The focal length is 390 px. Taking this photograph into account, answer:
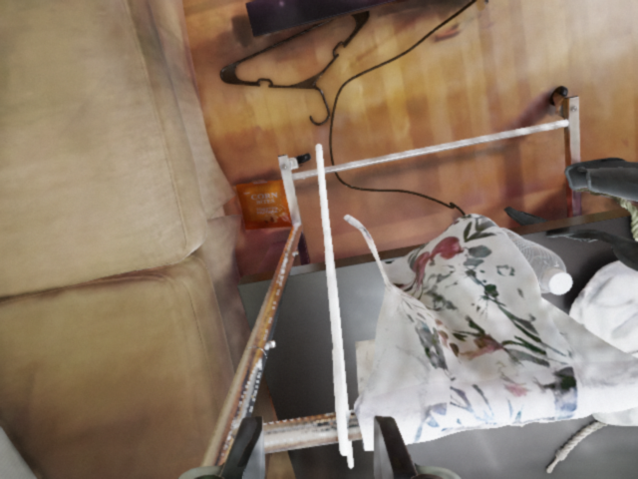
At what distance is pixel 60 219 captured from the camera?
26.79 inches

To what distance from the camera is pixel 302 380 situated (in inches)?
29.47

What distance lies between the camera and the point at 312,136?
1075 mm

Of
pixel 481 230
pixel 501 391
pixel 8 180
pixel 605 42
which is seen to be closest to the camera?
pixel 501 391

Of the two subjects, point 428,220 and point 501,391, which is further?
point 428,220

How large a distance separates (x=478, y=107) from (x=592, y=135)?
1.057 ft

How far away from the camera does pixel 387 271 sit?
1.944ft

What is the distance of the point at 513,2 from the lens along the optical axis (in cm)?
98.6

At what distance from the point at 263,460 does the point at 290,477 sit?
143.6 cm

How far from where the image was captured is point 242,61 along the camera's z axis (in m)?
1.026

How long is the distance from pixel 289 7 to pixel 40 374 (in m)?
0.923

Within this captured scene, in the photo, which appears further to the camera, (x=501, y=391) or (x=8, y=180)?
(x=8, y=180)

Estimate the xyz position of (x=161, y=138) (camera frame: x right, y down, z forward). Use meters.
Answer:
(-0.263, -0.170, 0.660)

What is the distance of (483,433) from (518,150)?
28.66 inches

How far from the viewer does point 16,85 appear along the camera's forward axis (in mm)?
621

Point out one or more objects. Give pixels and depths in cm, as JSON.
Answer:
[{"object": "white clothes hanger", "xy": [343, 439], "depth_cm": 27.5}, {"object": "twisted cord", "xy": [561, 451], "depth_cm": 76.9}, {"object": "dark grey garment", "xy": [607, 180], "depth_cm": 53.2}, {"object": "white patterned cloth", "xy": [451, 363], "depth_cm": 31.9}, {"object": "clothes rack", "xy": [228, 428], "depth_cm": 29.5}]

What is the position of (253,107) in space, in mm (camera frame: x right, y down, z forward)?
(-176, -355, 1059)

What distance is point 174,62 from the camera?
891 mm
